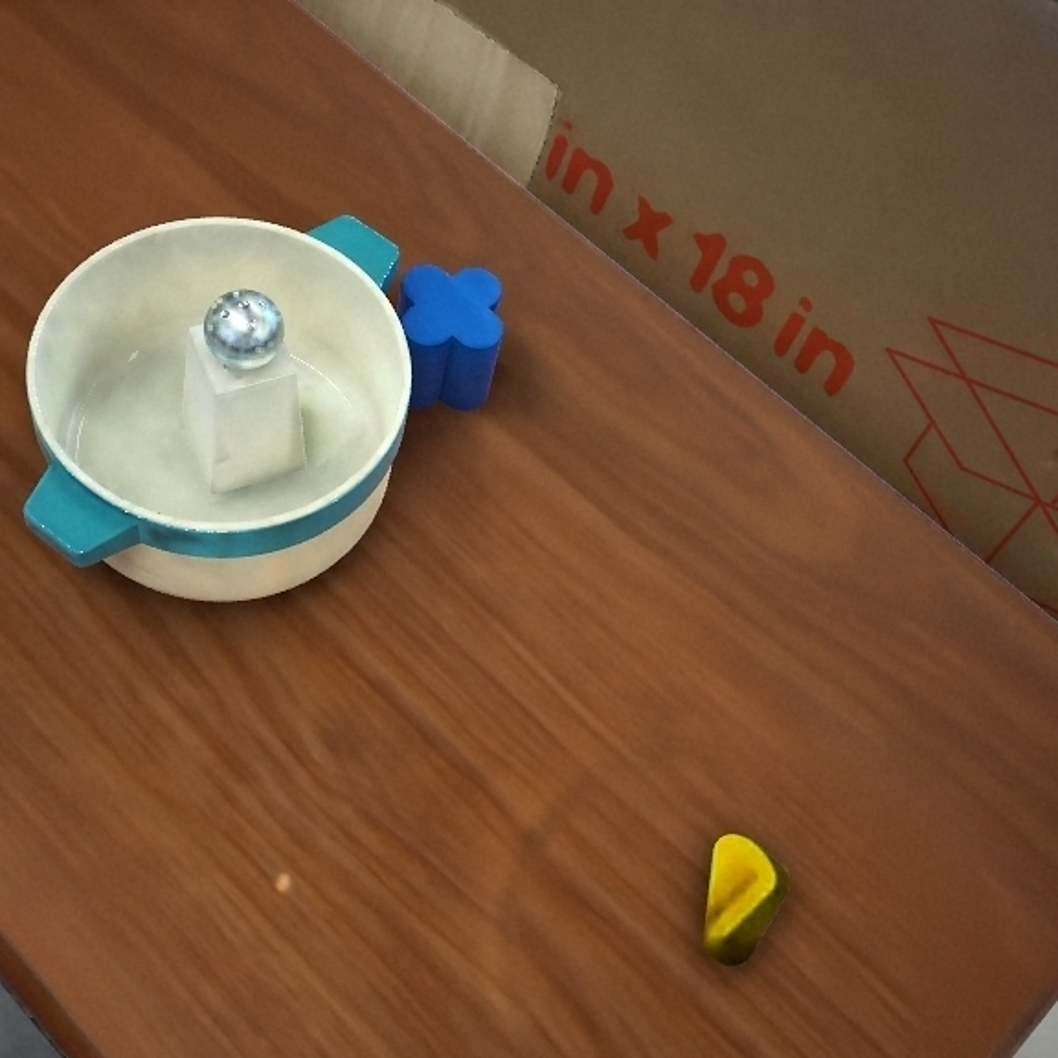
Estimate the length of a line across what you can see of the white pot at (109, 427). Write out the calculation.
Actual size ≈ 13.4 cm
Opposite edges: (217, 216), (217, 600)
Size in pixels = 600 - 216 = 384 px
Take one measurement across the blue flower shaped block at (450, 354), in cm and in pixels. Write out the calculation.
Actual size ≈ 4.8 cm
Opposite edges: (450, 275), (450, 405)
Size in pixels = 405 - 275 = 130 px
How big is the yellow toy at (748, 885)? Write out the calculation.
Actual size ≈ 3.9 cm
Opposite edges: (740, 964), (754, 841)
Size in pixels = sqrt((754 - 740)^2 + (964 - 841)^2) = 124 px
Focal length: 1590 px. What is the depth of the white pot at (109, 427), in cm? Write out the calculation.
Depth = focal length * actual size / size in pixels = 1590 * 13.4 / 384 = 55.5 cm
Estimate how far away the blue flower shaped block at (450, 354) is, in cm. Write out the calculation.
Depth = focal length * actual size / size in pixels = 1590 * 4.8 / 130 = 58.7 cm
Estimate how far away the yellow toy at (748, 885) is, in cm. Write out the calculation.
Depth = focal length * actual size / size in pixels = 1590 * 3.9 / 124 = 50.0 cm
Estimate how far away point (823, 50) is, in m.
0.557
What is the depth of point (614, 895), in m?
0.503
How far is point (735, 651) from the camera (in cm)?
55.1
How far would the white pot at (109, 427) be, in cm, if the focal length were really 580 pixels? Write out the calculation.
Depth = focal length * actual size / size in pixels = 580 * 13.4 / 384 = 20.2 cm
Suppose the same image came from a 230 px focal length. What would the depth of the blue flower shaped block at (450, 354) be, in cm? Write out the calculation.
Depth = focal length * actual size / size in pixels = 230 * 4.8 / 130 = 8.5 cm
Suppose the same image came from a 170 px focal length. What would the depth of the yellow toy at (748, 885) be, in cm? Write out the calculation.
Depth = focal length * actual size / size in pixels = 170 * 3.9 / 124 = 5.3 cm
